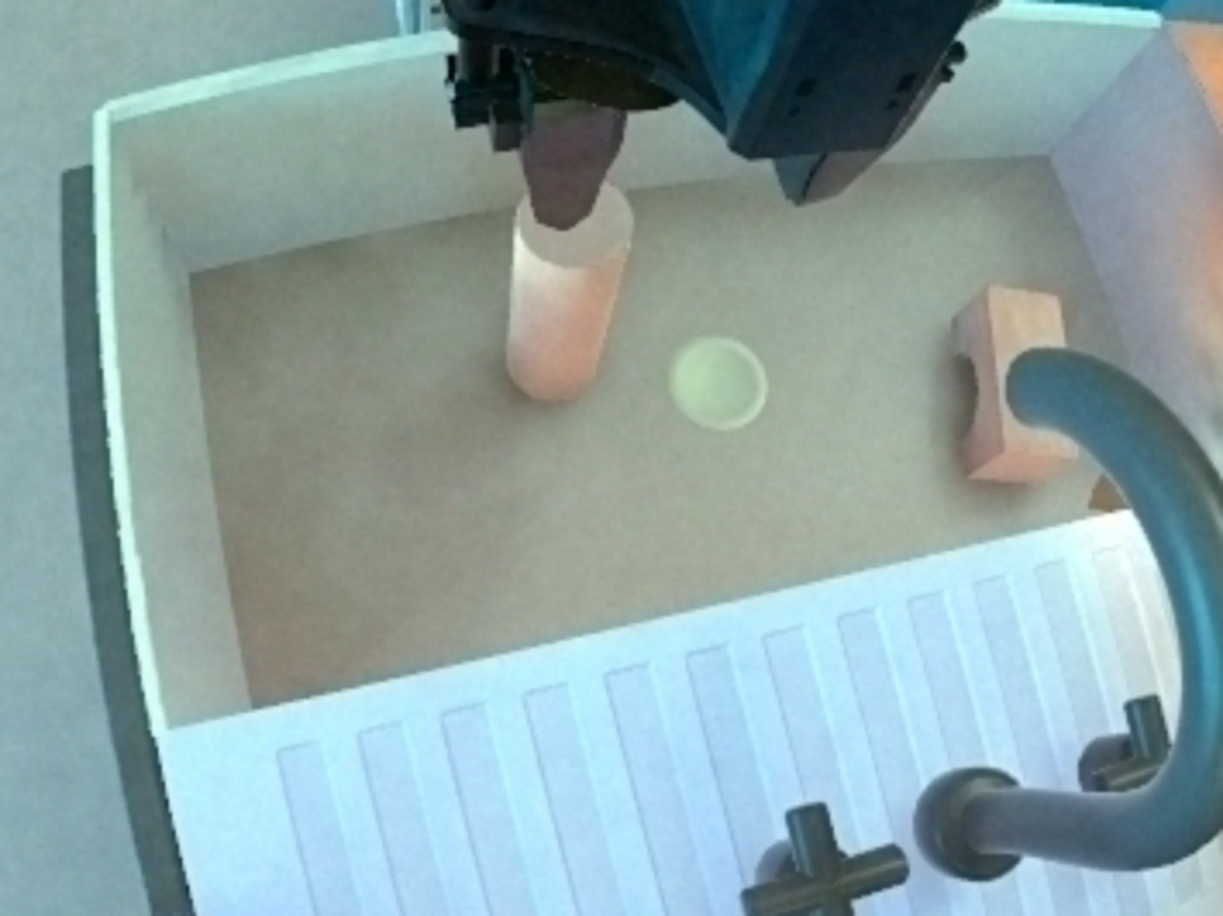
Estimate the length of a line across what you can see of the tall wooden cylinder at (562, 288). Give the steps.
Real span ≈ 2.7 cm
Edge pixels: (513, 285), (616, 292)
Apparent span = √((616 - 513)² + (292 - 285)²) = 103 px
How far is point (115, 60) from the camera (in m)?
0.781
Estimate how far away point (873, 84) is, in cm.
13.1
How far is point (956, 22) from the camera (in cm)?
12.0
